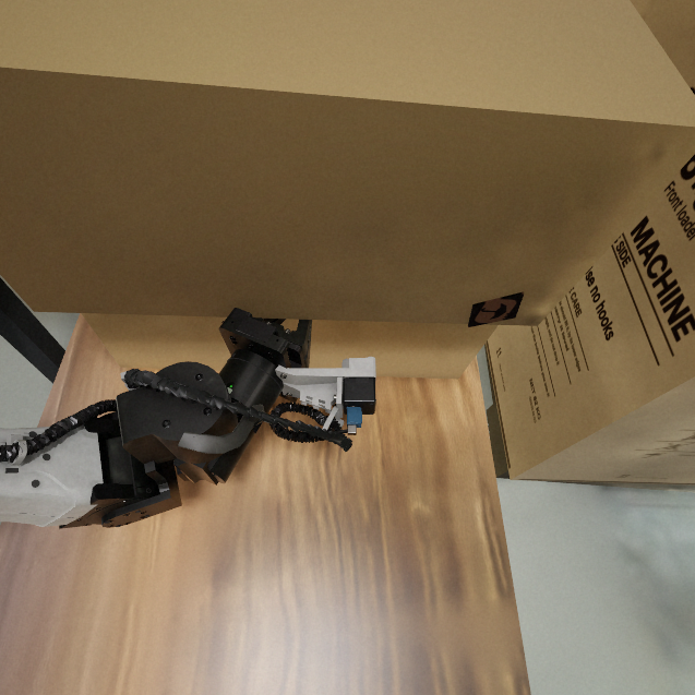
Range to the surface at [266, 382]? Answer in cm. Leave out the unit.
39.2

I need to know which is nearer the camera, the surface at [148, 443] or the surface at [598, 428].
surface at [148, 443]

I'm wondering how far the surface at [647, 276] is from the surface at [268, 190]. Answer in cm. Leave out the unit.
73.0

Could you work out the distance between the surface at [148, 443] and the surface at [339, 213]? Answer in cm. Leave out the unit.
20.3

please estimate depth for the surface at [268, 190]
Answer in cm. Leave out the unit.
29.4

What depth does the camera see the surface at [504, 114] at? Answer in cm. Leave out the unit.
25.2

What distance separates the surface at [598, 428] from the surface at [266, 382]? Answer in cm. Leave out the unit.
74.0

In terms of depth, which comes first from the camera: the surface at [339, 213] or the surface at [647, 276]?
surface at [339, 213]

